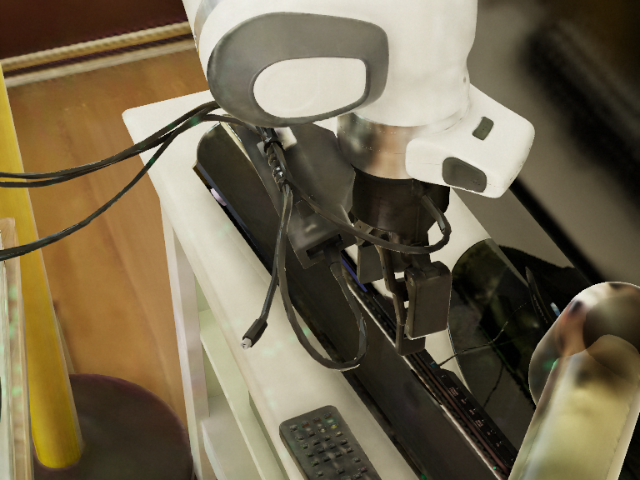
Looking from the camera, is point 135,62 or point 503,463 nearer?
point 503,463

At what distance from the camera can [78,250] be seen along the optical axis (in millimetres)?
2376

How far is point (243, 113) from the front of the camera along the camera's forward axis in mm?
901

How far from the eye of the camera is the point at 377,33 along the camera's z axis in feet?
2.90

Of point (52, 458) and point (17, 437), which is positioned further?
point (52, 458)

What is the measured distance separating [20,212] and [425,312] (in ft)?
2.50

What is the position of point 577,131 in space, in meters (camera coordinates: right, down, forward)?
(0.206, -0.087, 1.177)

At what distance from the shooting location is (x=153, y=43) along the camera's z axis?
2788 mm

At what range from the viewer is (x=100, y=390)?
209.0cm

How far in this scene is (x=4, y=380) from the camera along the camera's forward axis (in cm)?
114.3

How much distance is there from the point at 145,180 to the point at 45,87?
0.34 metres

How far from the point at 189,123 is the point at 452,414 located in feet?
1.05

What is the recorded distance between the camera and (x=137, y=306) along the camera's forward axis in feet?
7.48

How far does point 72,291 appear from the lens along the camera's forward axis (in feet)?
7.57

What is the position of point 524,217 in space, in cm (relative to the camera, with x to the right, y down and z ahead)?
(18.2, -2.0, 130.5)

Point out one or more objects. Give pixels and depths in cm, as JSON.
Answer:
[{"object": "black remote", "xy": [312, 433], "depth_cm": 124.4}]

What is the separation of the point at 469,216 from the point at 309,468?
0.38 meters

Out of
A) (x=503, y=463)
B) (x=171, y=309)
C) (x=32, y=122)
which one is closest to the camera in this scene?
(x=503, y=463)
